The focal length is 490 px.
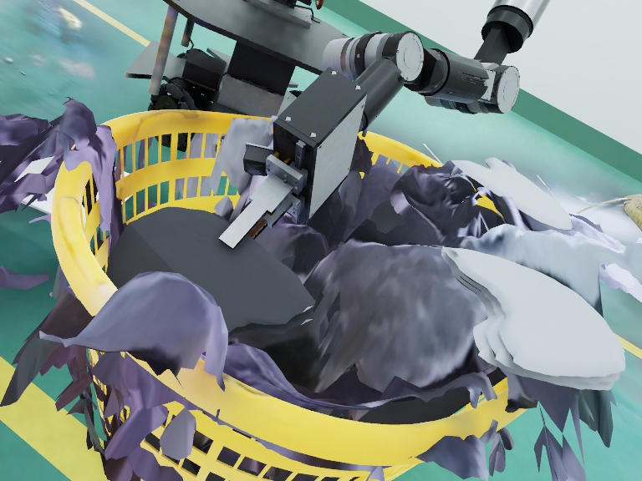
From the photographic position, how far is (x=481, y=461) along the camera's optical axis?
340 millimetres

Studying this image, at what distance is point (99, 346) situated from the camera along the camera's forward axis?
0.28 metres

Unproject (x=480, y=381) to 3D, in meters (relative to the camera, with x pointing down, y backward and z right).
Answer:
(0.107, -0.376, 0.121)

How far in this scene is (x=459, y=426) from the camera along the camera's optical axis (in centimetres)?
35.2

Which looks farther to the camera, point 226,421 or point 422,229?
point 422,229

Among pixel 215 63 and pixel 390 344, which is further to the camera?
pixel 215 63

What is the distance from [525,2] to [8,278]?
897 millimetres

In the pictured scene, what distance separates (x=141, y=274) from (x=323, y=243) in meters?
0.36

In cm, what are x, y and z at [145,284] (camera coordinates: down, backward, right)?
(2.4, -27.2, -9.7)

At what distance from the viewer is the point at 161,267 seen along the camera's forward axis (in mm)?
420

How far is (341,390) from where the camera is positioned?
40.0 centimetres

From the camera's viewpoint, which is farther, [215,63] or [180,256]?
[215,63]

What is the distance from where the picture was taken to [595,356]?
0.40 metres

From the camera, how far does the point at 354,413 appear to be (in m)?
0.44

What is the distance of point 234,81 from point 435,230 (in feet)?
2.18

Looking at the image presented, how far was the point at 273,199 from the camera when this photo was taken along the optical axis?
44.9cm

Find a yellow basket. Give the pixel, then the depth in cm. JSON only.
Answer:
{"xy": [285, 427], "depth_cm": 29.9}

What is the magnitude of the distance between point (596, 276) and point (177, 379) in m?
0.43
